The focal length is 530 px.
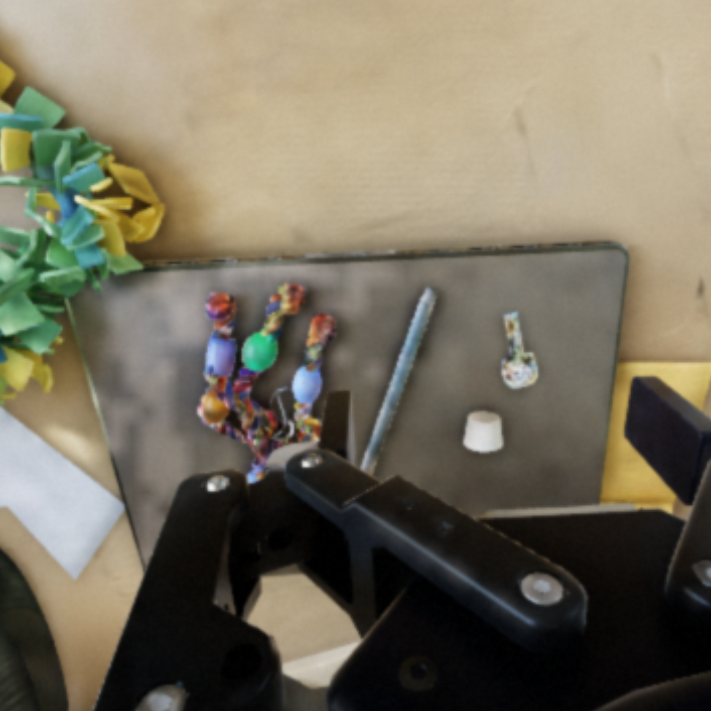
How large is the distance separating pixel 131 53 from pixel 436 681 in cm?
35.0

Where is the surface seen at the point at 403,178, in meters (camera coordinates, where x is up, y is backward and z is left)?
(0.110, -0.329, -0.031)

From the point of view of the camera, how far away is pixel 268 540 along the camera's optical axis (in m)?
0.113

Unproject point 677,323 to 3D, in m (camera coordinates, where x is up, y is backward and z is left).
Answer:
(0.023, -0.354, -0.229)

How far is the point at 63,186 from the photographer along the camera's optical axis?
305 millimetres

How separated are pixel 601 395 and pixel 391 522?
31.7cm

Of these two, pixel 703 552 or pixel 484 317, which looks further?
pixel 484 317

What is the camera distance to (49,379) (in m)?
0.338

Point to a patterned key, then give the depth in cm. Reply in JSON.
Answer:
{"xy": [518, 375], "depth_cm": 34.9}

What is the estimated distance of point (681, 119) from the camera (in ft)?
1.013

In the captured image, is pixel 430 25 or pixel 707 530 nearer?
pixel 707 530

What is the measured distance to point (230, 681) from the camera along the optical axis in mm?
67

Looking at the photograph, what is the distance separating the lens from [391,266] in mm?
330

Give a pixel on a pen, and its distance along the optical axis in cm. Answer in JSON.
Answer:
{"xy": [407, 363], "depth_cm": 34.2}

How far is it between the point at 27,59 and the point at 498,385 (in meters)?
0.337

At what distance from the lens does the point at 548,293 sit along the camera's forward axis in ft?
1.087

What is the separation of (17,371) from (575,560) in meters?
0.337

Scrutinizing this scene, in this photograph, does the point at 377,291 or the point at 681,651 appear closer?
the point at 681,651

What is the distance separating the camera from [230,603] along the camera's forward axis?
9.4 centimetres
